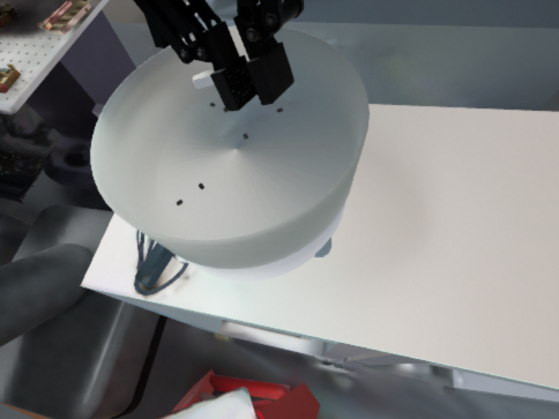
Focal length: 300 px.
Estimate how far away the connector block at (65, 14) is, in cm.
68.3
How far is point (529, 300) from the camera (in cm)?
31.8
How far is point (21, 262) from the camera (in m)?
0.751
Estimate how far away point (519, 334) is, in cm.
30.6
